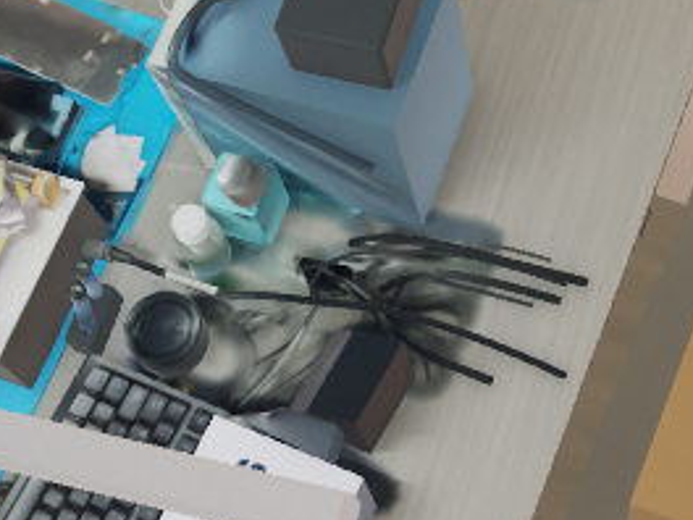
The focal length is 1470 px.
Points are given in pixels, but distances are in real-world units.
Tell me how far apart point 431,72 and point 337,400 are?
0.271 meters

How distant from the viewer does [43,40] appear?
1.423m

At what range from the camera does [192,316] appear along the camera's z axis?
126.2cm

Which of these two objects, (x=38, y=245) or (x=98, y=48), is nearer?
(x=38, y=245)

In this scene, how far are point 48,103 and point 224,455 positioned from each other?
407 millimetres

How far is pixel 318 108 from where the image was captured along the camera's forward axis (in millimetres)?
1135

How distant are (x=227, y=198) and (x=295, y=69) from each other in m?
0.162

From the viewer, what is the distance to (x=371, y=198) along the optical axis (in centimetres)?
128.1

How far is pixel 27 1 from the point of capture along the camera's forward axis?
1443 mm

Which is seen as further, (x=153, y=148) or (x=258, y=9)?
(x=153, y=148)

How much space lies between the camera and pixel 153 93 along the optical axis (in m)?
1.382

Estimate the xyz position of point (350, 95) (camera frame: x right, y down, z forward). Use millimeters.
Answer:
(3, -126, 1134)

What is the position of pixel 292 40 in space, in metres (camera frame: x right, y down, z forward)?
(-0.040, -0.162, 1.095)

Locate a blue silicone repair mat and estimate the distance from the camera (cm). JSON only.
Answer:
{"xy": [148, 111], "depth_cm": 137.5}

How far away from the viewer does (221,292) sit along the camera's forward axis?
1.266 metres

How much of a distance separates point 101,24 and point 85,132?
111 mm

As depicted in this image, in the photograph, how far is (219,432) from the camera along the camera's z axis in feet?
3.865
